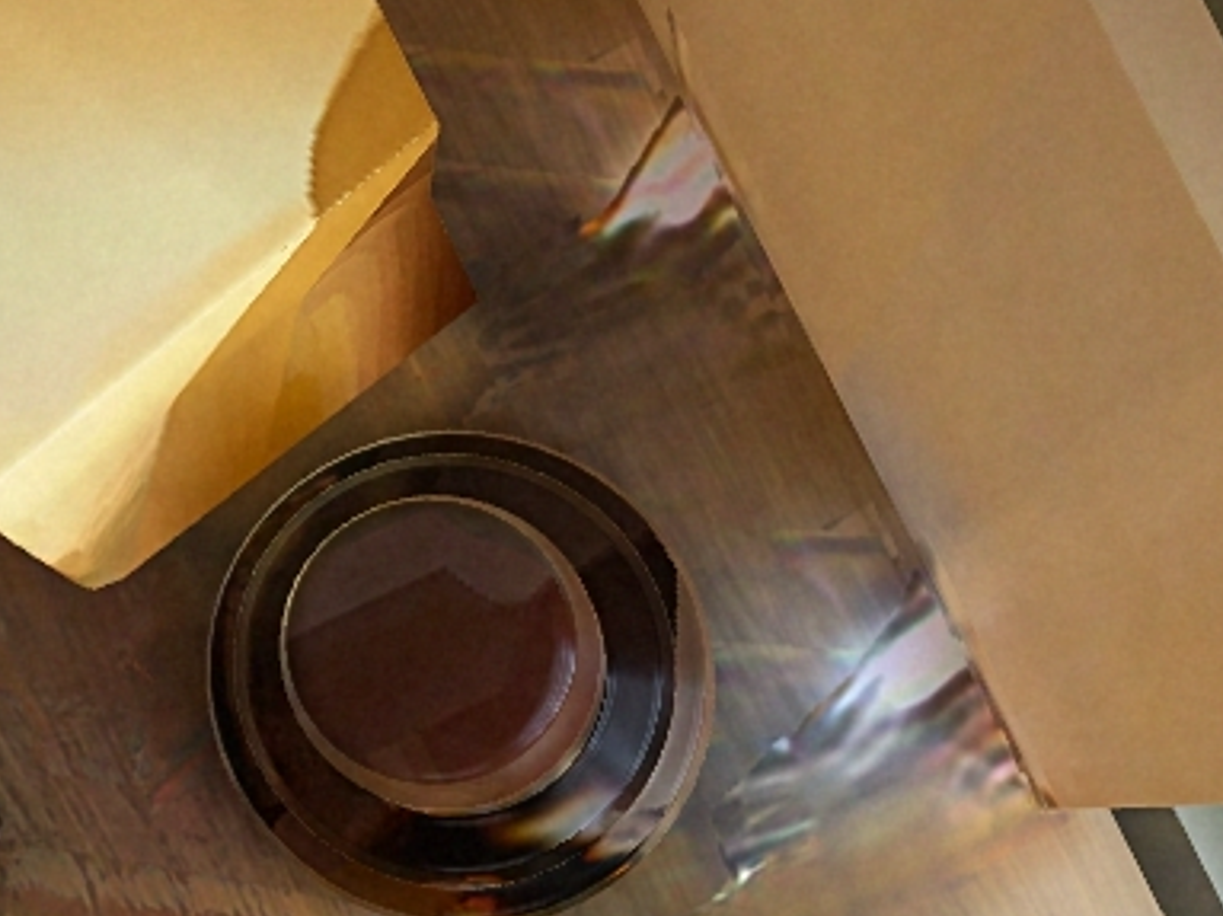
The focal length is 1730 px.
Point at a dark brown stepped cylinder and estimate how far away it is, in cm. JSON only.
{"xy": [461, 668], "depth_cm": 36.8}
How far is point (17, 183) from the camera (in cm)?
34.0
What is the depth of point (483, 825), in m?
0.44
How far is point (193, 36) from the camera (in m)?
0.36
